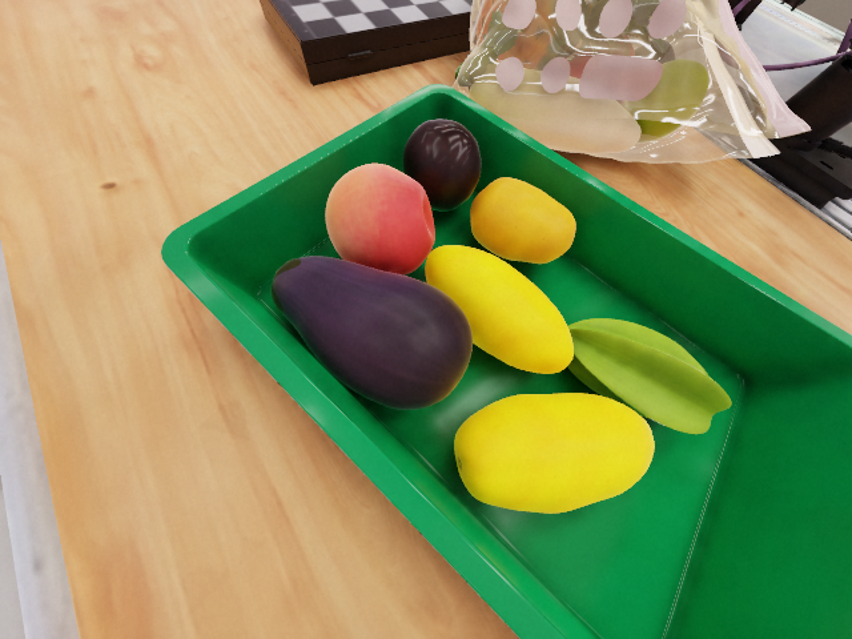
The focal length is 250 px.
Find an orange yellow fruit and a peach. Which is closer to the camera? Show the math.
Orange yellow fruit: pixel (515, 234), depth ≈ 18.2 cm
Peach: pixel (392, 237), depth ≈ 14.9 cm
Comparison: 14.9 < 18.2
Answer: peach
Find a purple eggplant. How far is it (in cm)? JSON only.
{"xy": [373, 336], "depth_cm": 11.2}
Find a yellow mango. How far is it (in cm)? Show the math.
Location: (522, 332)
Opposite edges: (432, 251), (565, 367)
Span in pixels = √((565 − 432)² + (367 − 251)²) = 176 px
True span ≈ 11.3 cm
Depth = focal length × true span ÷ span in pixels = 250 × 11.3 ÷ 176 = 16.1 cm
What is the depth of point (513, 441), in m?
0.12
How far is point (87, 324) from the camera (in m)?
0.18
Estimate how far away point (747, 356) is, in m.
0.19
